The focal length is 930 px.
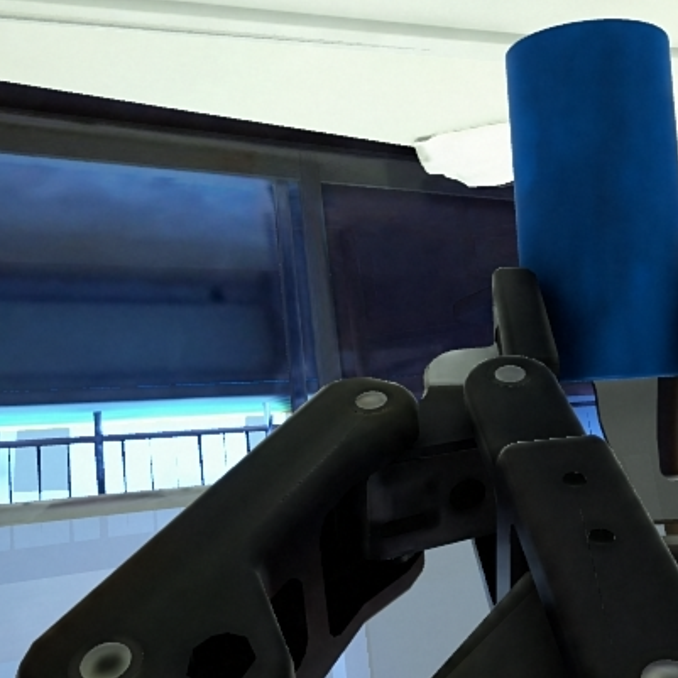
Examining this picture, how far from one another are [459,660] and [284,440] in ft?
0.118

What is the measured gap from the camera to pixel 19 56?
0.509 m

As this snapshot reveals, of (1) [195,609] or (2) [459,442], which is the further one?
(2) [459,442]

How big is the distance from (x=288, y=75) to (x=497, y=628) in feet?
1.673

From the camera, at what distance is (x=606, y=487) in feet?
0.303

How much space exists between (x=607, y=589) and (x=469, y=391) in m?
0.045

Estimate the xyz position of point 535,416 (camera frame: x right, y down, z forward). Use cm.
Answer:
(2.4, 0.9, 11.3)

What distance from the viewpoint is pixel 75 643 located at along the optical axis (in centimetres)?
8.6

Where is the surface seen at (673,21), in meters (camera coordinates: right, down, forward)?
(0.114, -0.108, 0.303)

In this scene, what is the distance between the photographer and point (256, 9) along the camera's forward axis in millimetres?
272

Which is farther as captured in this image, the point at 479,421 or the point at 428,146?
the point at 428,146

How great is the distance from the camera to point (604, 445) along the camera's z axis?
0.099 metres

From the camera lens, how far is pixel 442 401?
5.06 inches

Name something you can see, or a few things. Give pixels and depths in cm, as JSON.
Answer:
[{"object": "white crumpled sheet", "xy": [491, 146], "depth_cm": 67.3}, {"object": "blue cylinder", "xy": [612, 212], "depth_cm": 14.9}]

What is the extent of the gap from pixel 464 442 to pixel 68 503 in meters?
1.975

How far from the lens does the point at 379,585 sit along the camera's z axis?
0.404 feet

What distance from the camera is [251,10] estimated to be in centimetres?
27.2

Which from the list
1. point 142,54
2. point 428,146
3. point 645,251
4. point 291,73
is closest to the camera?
point 645,251
